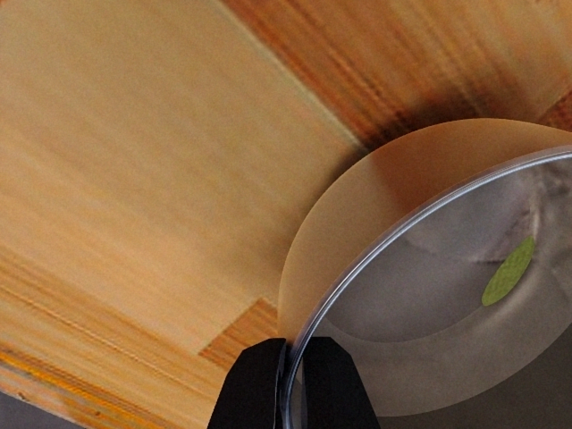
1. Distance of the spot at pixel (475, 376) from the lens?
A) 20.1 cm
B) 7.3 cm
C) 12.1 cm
A)
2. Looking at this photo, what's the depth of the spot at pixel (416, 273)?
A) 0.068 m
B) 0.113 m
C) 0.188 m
C)
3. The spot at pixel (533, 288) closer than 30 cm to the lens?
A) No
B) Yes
B)
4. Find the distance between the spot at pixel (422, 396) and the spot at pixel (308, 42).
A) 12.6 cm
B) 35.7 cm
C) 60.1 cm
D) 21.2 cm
A)
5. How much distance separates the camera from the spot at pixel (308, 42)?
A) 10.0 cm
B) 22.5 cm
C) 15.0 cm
C)
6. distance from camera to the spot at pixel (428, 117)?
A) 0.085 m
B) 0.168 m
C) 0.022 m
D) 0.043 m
B)
